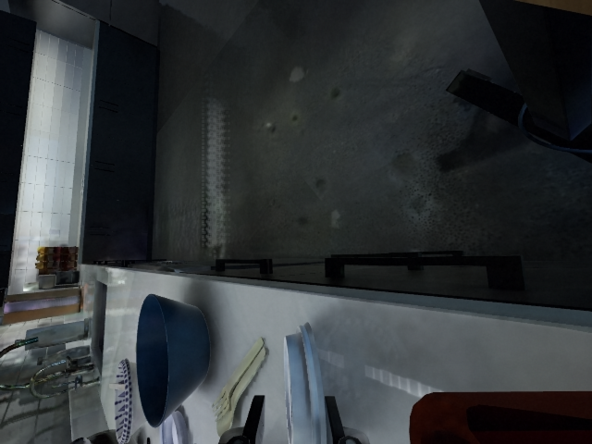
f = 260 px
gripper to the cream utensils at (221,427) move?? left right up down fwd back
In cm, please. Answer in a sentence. The end effector reaches the cream utensils at (221,427) with its fingertips after moving 9.3 centimetres to the left, 12.4 centimetres down and 16.5 centimetres forward.
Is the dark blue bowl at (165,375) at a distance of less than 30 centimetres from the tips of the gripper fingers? No
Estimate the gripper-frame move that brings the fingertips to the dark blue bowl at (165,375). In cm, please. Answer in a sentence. Go 21.5 centimetres to the left, 11.1 centimetres down and 26.7 centimetres forward.
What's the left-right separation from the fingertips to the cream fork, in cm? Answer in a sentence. To be in line with the cream fork, the fingertips should slide 8.3 centimetres to the left.
